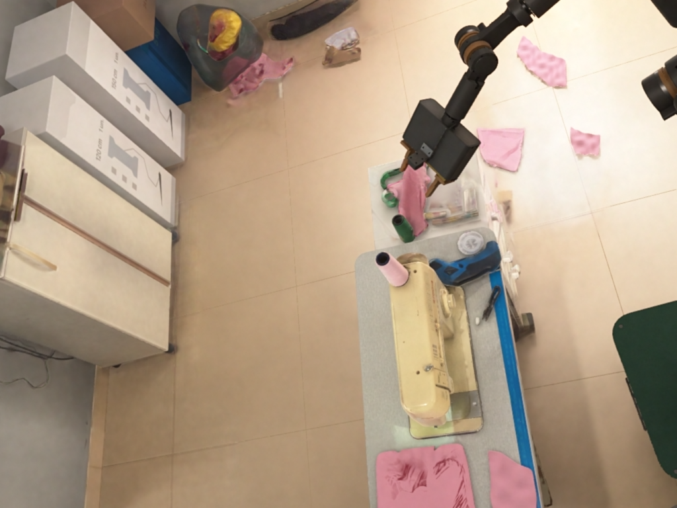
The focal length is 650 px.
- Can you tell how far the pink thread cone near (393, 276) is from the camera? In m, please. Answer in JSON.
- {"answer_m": 1.5}
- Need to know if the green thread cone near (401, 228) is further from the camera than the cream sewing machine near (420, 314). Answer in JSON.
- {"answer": true}
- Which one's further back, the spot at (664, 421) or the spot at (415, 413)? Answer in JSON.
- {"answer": "spot at (664, 421)"}
